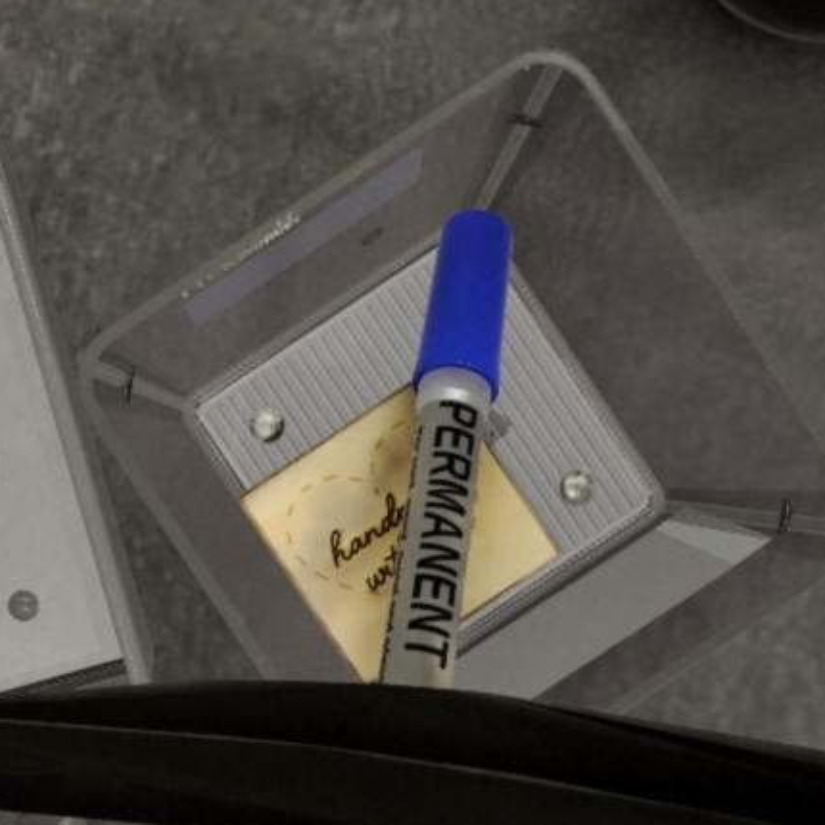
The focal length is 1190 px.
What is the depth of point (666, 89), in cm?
27.3
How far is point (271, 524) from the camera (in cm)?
24.8
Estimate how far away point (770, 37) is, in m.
0.27
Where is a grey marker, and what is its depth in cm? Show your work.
Location: (430, 584)
Edge pixels: (403, 522), (469, 532)
Size in the image = √((469 - 403)² + (532 - 522)²) = 67 px
True size ≈ 1.2 cm
Distance from the camera = focal length × true size / size in the image = 1190 × 1.2 / 67 = 21.3 cm
